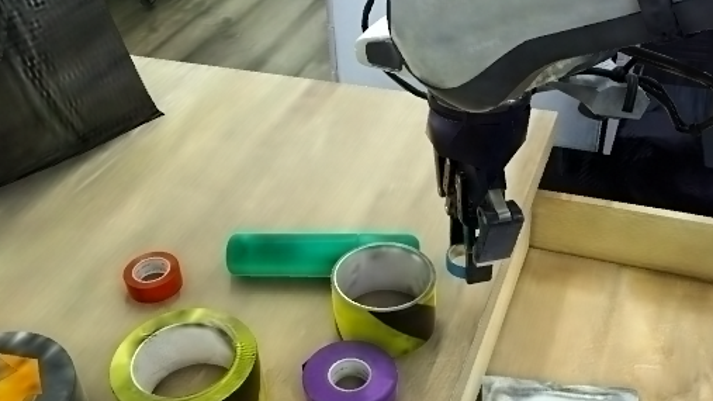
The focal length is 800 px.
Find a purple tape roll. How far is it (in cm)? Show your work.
Location: (317, 394)
Opposite edges: (302, 382), (397, 382)
Apparent span = 397 − 302 = 95 px
Real span ≈ 7.3 cm
Distance = focal length × real span ÷ apparent span = 800 × 7.3 ÷ 95 = 61.5 cm
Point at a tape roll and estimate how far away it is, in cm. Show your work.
Location: (397, 262)
Opposite edges: (333, 299), (435, 299)
Apparent span = 435 − 333 = 102 px
Real span ≈ 8.2 cm
Distance = focal length × real span ÷ apparent span = 800 × 8.2 ÷ 102 = 64.3 cm
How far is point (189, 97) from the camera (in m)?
1.029
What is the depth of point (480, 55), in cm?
37.5
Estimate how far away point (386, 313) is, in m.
0.621
